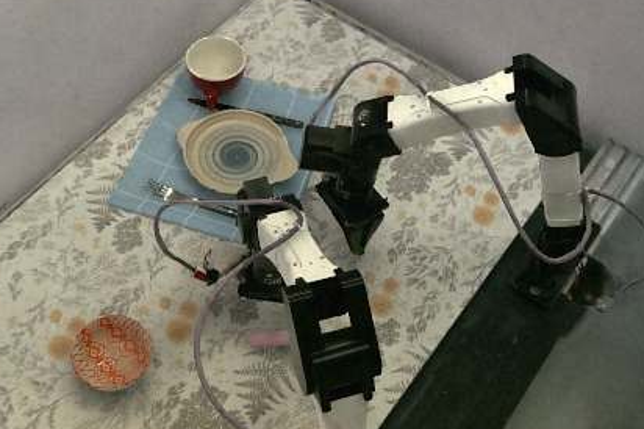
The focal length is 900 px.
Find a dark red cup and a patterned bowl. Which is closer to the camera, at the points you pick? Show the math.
Dark red cup: pixel (222, 66), depth ~ 172.3 cm
Patterned bowl: pixel (97, 362), depth ~ 136.4 cm
Compare the depths: 136.4 < 172.3
Closer to the camera: patterned bowl
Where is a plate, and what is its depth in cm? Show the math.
Location: (230, 135)
Edges: (186, 167), (284, 134)
Apparent size = sqrt((284 - 186)**2 + (167 - 134)**2) = 103 px
Physical size ~ 18.8 cm
Depth = focal length * physical size / apparent size = 900 * 18.8 / 103 = 164.3 cm
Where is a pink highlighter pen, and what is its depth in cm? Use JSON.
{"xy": [280, 338], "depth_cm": 139.4}
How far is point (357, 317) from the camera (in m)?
1.000
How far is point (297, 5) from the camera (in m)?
1.854
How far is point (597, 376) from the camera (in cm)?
139.4
